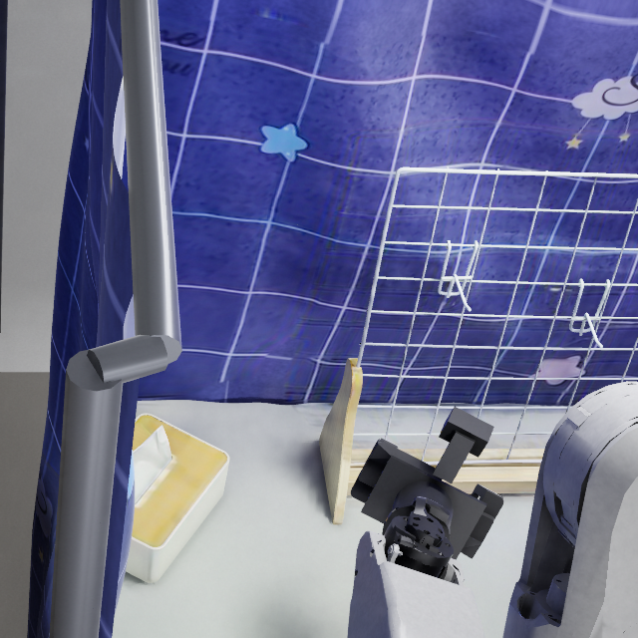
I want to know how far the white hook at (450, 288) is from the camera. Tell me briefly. Around 180 centimeters.
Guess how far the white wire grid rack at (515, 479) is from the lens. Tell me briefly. Around 202 centimeters.
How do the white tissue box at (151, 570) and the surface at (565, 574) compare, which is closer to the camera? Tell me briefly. It's the surface at (565, 574).
